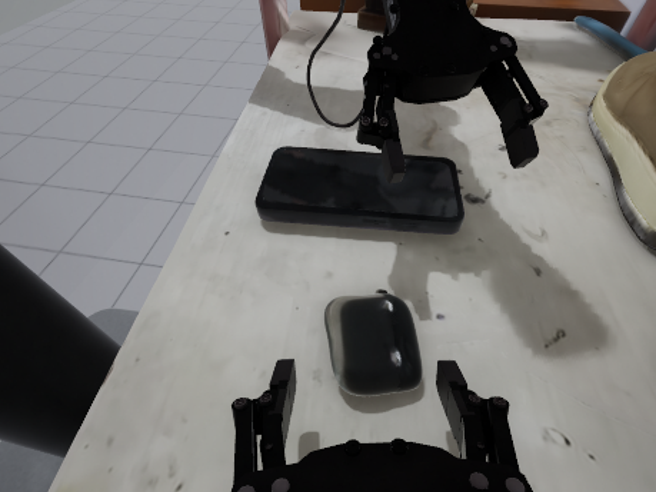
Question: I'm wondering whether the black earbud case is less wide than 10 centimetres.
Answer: Yep.

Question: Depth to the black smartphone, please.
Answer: Roughly 27.8 centimetres.

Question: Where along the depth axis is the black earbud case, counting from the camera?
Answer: Looks like 19.6 centimetres.

